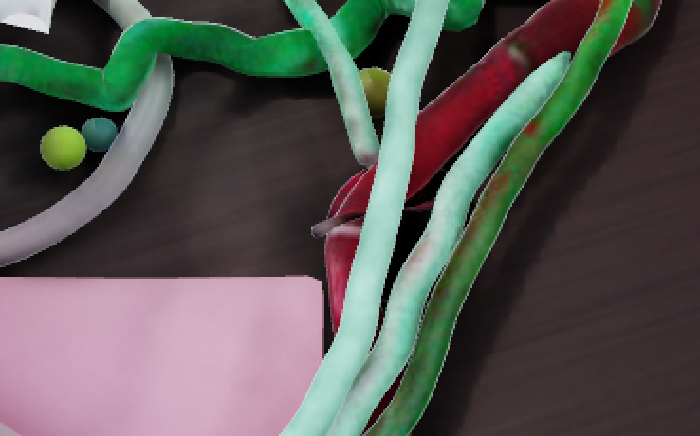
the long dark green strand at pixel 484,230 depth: 24 centimeters.
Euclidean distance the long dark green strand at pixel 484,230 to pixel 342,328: 3 centimeters.
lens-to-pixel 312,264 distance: 26 centimeters.
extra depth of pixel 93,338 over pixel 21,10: 5 centimeters.
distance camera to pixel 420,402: 23 centimeters.
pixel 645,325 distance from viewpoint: 25 centimeters.
